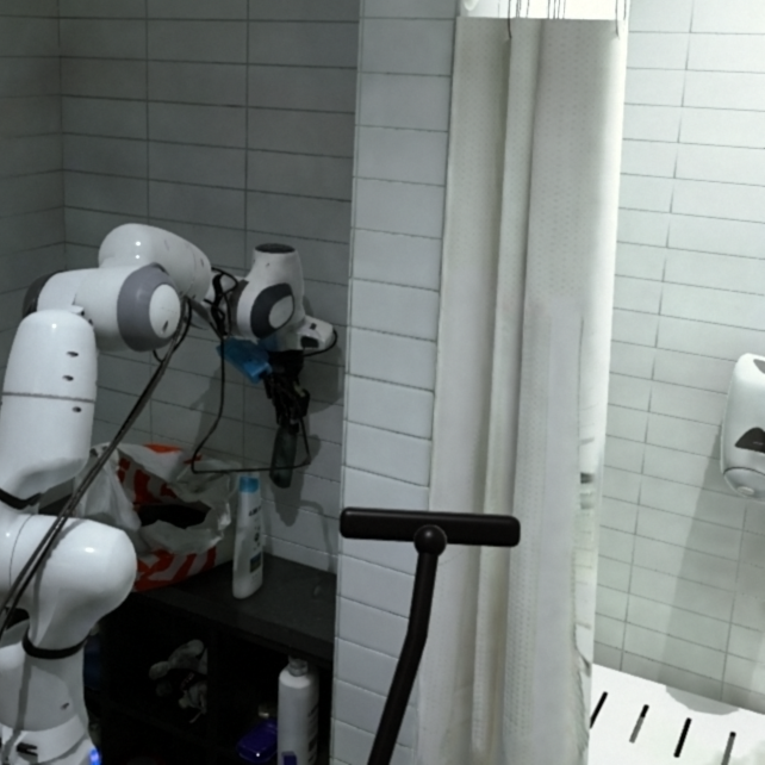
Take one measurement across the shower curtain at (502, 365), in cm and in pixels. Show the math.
Physical span ≈ 23.4 cm
Endpoints: (437, 362), (608, 371)
Span in pixels = sqrt((608 - 437)^2 + (371 - 362)^2) = 171 px
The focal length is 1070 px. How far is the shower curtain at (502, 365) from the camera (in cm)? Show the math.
Distance = focal length * physical span / span in pixels = 1070 * 23.4 / 171 = 146.4 cm
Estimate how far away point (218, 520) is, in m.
1.881
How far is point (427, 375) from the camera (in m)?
1.538
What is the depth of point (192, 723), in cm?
201.5
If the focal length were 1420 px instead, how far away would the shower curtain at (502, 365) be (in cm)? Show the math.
Distance = focal length * physical span / span in pixels = 1420 * 23.4 / 171 = 194.3 cm
